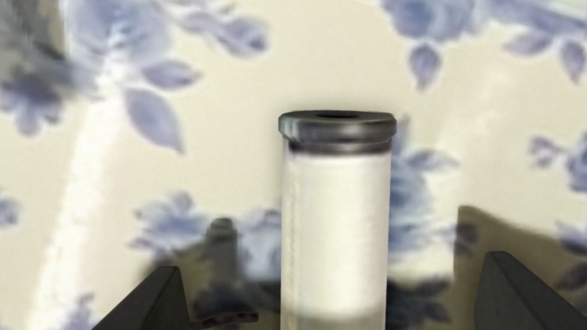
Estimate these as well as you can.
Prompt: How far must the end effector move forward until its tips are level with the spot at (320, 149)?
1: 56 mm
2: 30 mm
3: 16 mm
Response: 3

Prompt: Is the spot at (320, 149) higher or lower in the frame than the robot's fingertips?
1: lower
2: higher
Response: 2

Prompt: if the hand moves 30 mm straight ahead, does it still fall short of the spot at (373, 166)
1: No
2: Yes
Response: 1

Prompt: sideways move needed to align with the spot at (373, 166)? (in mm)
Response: 7 mm right

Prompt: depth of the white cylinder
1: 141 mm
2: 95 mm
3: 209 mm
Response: 2

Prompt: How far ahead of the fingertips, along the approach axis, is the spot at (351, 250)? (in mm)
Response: 8 mm

